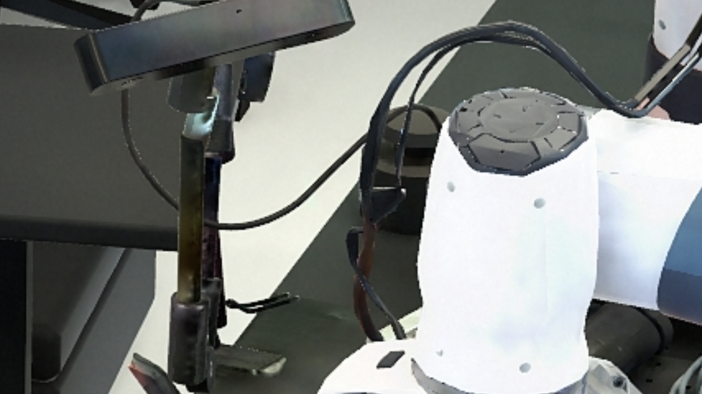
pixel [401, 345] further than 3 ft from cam Yes.
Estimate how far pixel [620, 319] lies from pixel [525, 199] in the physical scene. 2.3 ft.
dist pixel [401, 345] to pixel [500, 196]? 0.5 ft.
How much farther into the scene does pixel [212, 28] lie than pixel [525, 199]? 1.5 ft.
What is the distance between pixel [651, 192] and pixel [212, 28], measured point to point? 1.5 ft.
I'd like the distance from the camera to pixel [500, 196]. 6.2 ft.
